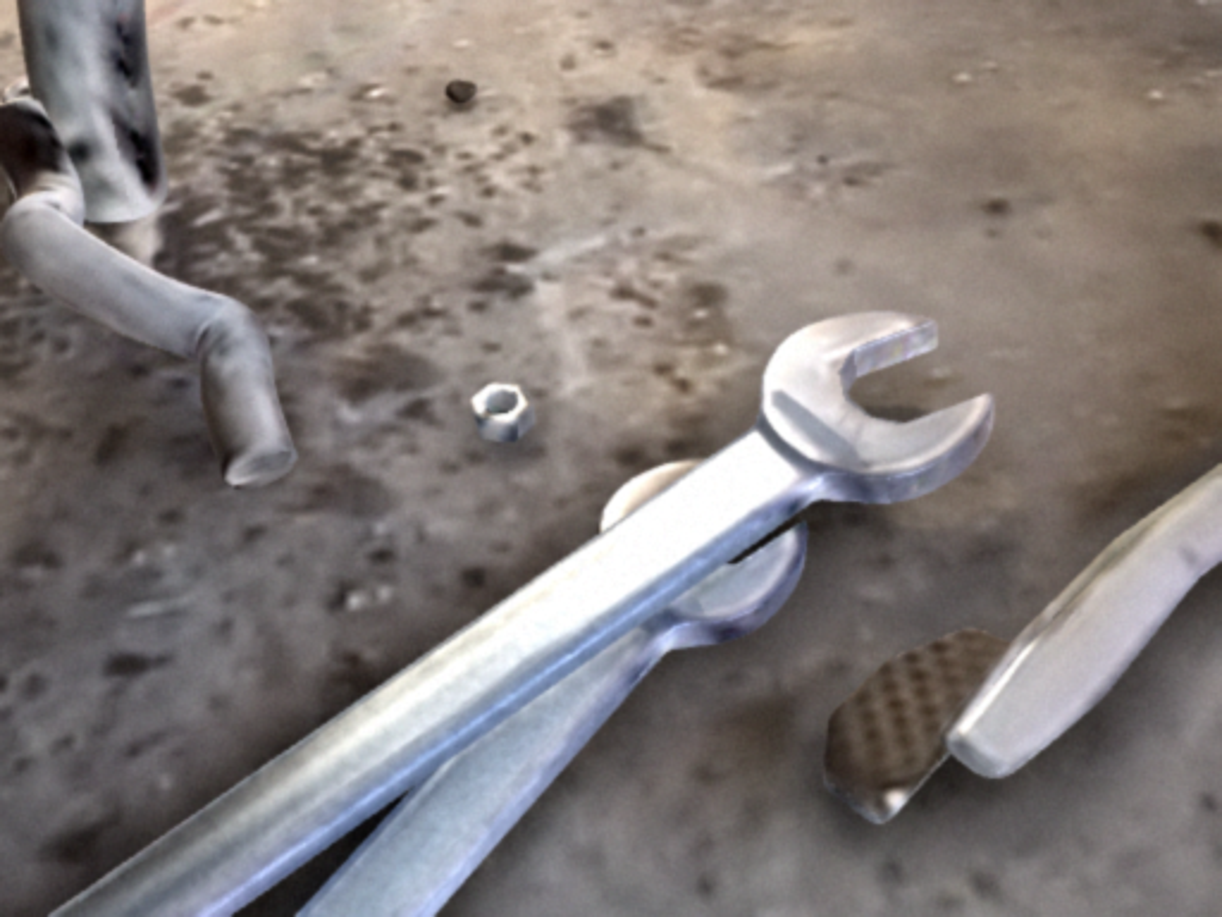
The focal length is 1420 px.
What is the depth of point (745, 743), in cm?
20.8
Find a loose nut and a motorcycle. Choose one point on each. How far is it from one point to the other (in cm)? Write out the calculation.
Loose nut: at (504, 397), depth ≈ 25.3 cm
Motorcycle: at (84, 82), depth ≈ 27.7 cm
Offset across the image ≈ 10.4 cm
Depth offset = 27.7 - 25.3 = 2.4 cm
Straight-line distance = √(offset across the image² + depth offset²) = √(10.4² + 2.4²) = 10.7 cm
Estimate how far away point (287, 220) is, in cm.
29.6
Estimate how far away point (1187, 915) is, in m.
0.189
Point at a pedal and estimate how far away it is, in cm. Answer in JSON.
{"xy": [1101, 617], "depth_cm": 20.8}
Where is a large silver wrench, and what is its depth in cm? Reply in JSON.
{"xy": [416, 853], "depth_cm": 19.0}
